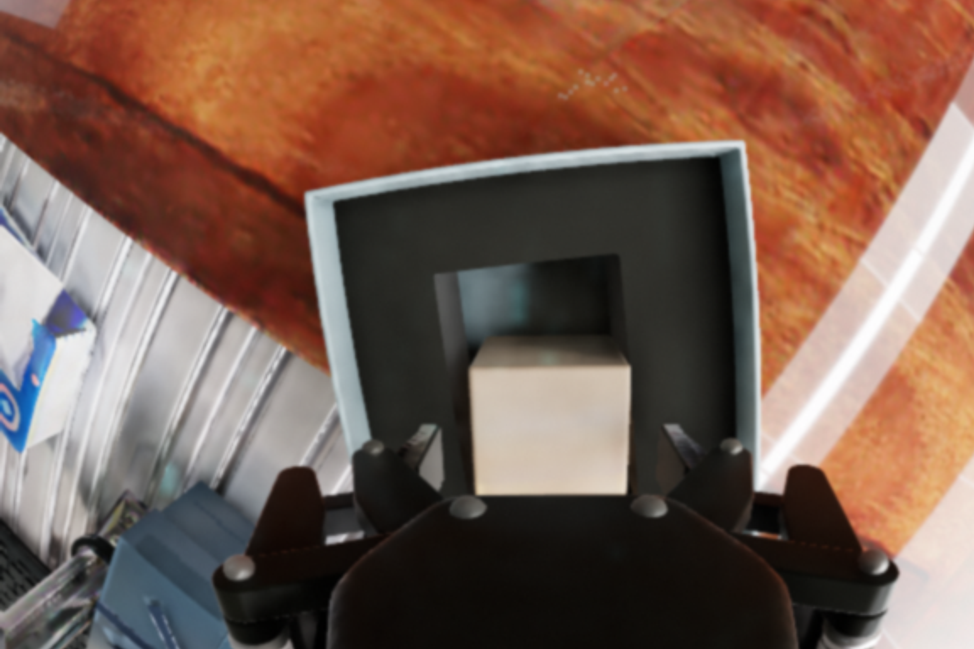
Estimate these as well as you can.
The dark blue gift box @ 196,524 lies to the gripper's left.
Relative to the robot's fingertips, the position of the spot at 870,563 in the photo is lower.
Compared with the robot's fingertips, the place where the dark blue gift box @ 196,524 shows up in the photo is lower.
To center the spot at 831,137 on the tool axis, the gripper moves 0.14m right and 0.13m up.
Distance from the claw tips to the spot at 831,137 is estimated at 0.20m.
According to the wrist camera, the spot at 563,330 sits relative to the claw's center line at 0.03m up.
